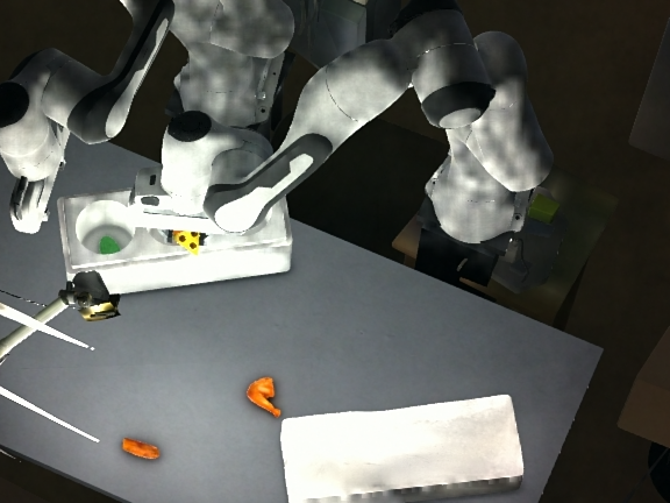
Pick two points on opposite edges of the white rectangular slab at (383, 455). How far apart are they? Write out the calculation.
Real size ~ 40.1 cm
Edge pixels: (285, 466), (519, 441)
Size in the image = sqrt((519 - 285)**2 + (466 - 441)**2) = 235 px
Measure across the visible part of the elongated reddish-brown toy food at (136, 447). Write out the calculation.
Real size ~ 6.5 cm
Edge pixels: (123, 443), (159, 455)
Size in the image = sqrt((159 - 123)**2 + (455 - 443)**2) = 38 px
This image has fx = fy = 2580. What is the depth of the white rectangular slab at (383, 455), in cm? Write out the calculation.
Distance = focal length * real size / size in the image = 2580 * 40.1 / 235 = 440.2 cm
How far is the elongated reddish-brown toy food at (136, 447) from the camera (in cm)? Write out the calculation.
Distance = focal length * real size / size in the image = 2580 * 6.5 / 38 = 441.3 cm
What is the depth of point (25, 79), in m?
3.882
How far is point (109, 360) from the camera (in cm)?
451.3
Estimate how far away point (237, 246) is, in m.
4.469
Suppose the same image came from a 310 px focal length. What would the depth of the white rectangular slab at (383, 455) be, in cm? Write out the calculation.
Distance = focal length * real size / size in the image = 310 * 40.1 / 235 = 52.9 cm
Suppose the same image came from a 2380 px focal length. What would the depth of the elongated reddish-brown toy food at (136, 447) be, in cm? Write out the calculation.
Distance = focal length * real size / size in the image = 2380 * 6.5 / 38 = 407.1 cm
